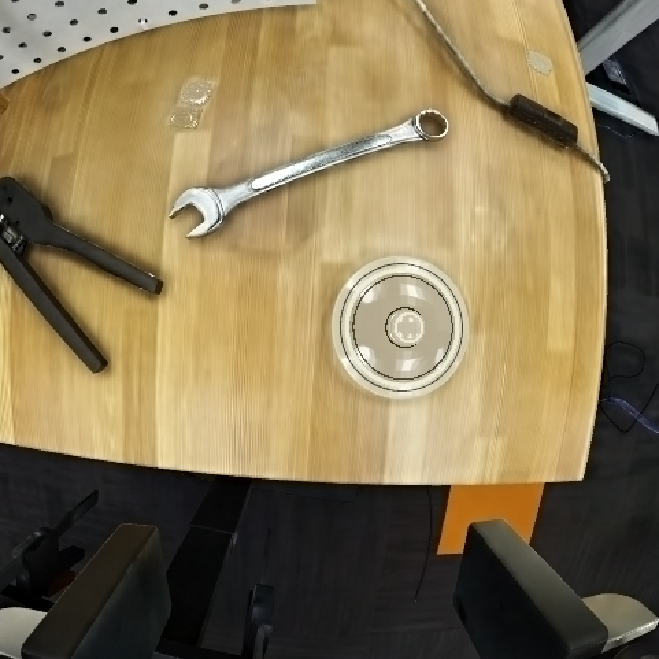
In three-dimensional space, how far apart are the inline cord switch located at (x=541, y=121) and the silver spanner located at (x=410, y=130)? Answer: roughly 10.8 cm
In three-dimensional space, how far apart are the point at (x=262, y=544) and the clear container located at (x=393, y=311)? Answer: roughly 98.9 cm
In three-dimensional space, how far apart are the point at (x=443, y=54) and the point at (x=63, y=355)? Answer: roughly 37.5 cm
